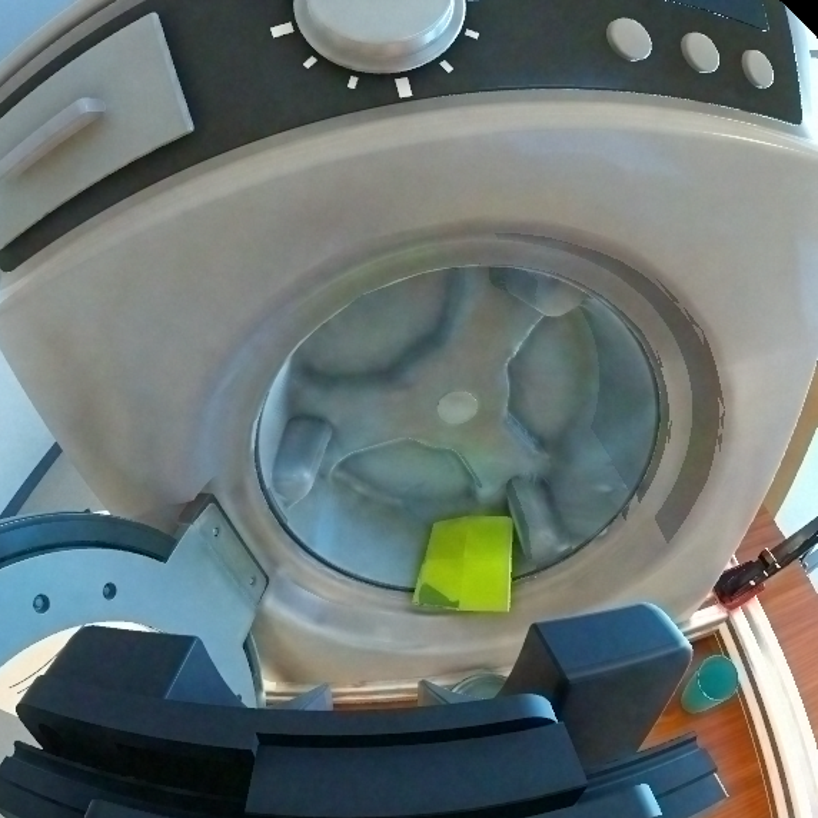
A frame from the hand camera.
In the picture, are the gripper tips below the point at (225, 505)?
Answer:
yes
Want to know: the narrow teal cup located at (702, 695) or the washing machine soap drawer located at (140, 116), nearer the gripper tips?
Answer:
the washing machine soap drawer
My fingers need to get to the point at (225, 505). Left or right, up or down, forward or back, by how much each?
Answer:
8 centimeters left, 3 centimeters up, 10 centimeters forward
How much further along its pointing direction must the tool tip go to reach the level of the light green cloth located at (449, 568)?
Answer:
14 centimeters
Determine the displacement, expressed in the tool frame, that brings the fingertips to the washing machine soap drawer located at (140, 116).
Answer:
8 centimeters left, 20 centimeters up, 2 centimeters forward
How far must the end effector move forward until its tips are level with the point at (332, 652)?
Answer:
12 centimeters
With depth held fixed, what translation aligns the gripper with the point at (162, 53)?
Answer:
7 centimeters left, 22 centimeters up
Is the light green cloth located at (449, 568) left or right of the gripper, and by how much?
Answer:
6 centimeters right
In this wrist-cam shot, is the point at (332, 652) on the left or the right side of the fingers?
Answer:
left
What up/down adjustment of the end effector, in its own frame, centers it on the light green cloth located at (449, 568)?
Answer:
4 centimeters down
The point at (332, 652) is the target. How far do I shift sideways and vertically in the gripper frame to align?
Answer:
3 centimeters left, 10 centimeters down
